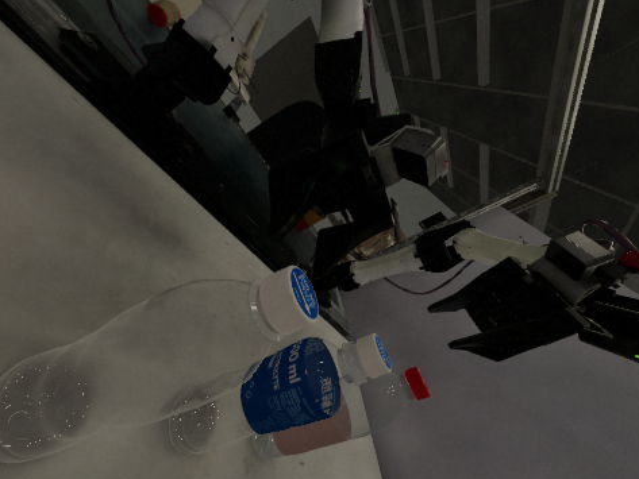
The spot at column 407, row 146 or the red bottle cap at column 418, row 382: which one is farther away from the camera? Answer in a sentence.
The red bottle cap at column 418, row 382 is further away.

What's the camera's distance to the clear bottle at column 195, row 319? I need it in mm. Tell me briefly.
Around 89 millimeters.

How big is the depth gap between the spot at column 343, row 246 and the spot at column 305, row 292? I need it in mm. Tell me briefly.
169 millimeters farther.

